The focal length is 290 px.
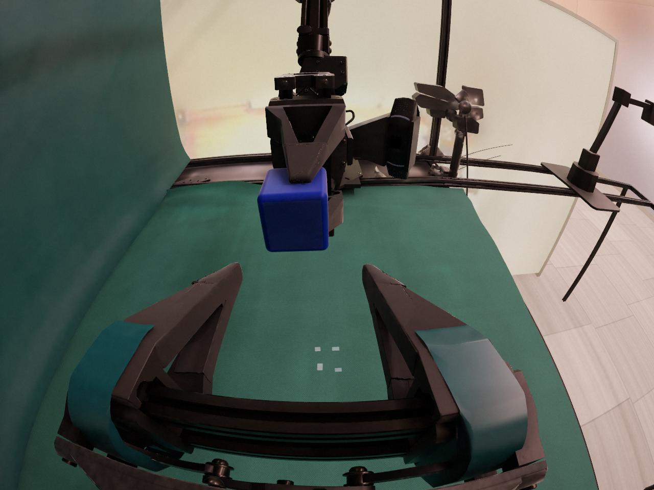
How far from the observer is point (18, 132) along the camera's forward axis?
21.1 centimetres

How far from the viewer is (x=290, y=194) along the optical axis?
153 millimetres

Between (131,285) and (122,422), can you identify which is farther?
(131,285)

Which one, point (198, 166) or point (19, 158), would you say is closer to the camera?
point (19, 158)

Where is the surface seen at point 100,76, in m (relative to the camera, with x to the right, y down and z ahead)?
(-0.422, -0.315, 0.357)

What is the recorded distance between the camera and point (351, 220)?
0.533 m

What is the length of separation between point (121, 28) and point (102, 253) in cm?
46.3

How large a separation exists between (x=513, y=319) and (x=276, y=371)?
32.6 cm

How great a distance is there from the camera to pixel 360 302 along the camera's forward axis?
14.93 inches

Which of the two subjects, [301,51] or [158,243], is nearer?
[301,51]

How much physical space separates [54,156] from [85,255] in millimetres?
173

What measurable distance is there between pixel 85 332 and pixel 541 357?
2.133 ft

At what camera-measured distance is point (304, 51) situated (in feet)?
1.097

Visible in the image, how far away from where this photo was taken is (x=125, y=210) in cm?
48.3

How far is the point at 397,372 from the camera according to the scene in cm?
10.7

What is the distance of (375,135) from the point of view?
281 mm

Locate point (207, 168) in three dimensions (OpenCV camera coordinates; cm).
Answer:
(-34.0, -21.8, 75.5)
